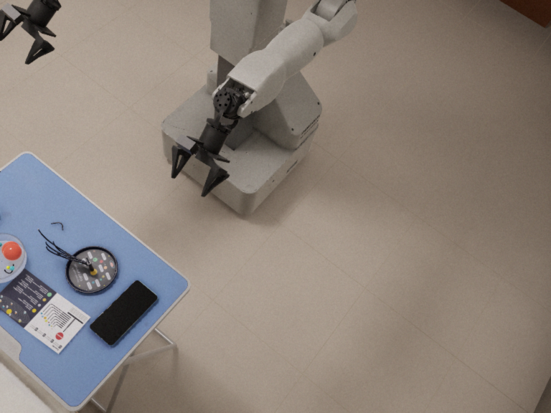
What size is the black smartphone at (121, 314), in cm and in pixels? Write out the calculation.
Real span ≈ 15.8 cm
Edge pixels: (99, 336), (148, 288)
Apparent span = √((148 - 99)² + (336 - 288)²) = 69 px
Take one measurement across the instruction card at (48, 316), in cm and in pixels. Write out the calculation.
Real span ≈ 20.8 cm
Edge pixels: (7, 285), (74, 335)
Apparent span = √((74 - 7)² + (335 - 285)²) = 84 px
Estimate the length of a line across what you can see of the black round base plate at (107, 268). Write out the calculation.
Real span ≈ 12.4 cm
Edge pixels: (65, 269), (117, 269)
Apparent span = 117 - 65 = 52 px
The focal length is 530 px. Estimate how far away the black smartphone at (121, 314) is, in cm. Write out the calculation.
Distance = focal length · real span / apparent span = 530 · 15.8 / 69 = 121.4 cm
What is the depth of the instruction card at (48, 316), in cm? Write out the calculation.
Distance = focal length · real span / apparent span = 530 · 20.8 / 84 = 131.2 cm
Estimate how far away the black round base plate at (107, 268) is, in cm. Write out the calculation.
Distance = focal length · real span / apparent span = 530 · 12.4 / 52 = 126.4 cm
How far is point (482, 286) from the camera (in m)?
2.32
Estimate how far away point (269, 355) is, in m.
2.05
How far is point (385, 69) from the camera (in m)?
2.84
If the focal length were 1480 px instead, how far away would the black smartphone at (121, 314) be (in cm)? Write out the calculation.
Distance = focal length · real span / apparent span = 1480 · 15.8 / 69 = 338.9 cm
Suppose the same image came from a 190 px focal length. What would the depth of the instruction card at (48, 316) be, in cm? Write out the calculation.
Distance = focal length · real span / apparent span = 190 · 20.8 / 84 = 47.0 cm
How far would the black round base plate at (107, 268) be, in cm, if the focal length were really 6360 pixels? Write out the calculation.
Distance = focal length · real span / apparent span = 6360 · 12.4 / 52 = 1516.6 cm
